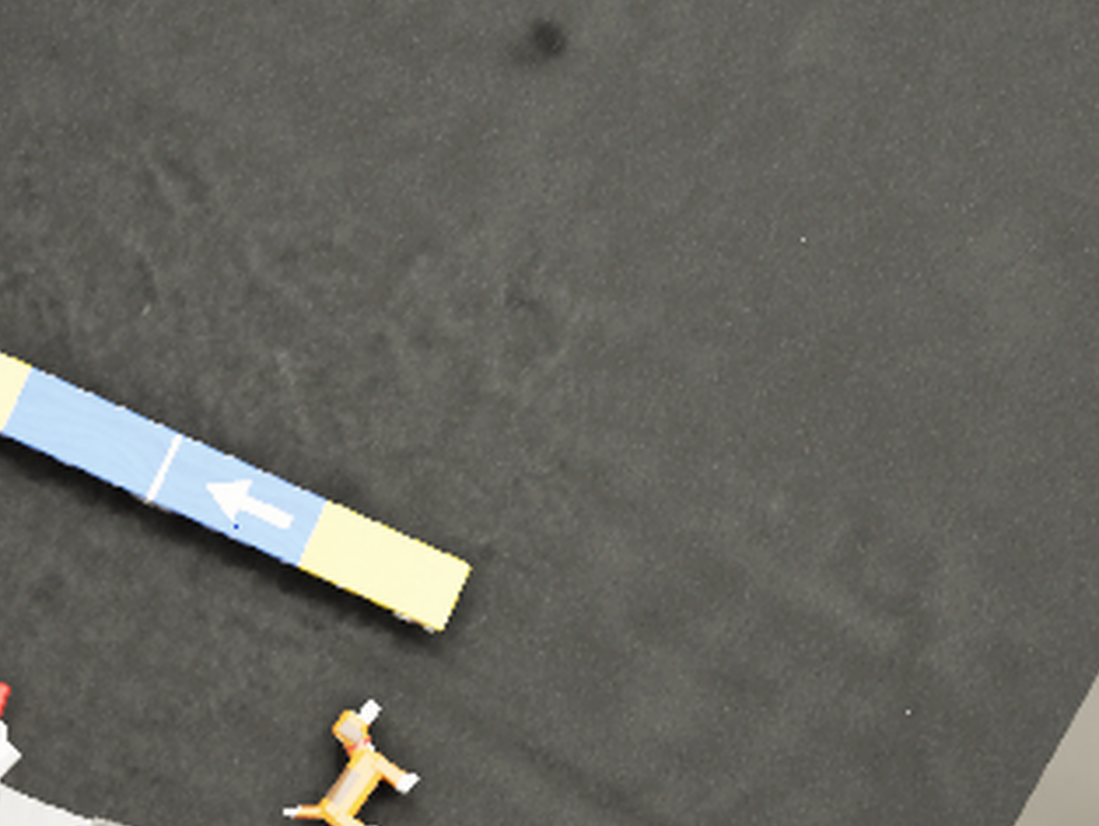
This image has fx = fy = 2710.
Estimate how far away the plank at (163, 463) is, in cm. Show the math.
True span: about 2.7 cm
Opposite edges: (146, 503), (176, 434)
Span in the image = sqrt((176 - 146)^2 + (503 - 434)^2) = 75 px
Distance from the camera = focal length * true span / span in the image = 2710 * 2.7 / 75 = 97.6 cm
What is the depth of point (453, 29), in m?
1.019
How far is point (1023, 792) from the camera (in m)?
1.011
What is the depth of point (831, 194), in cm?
102.8
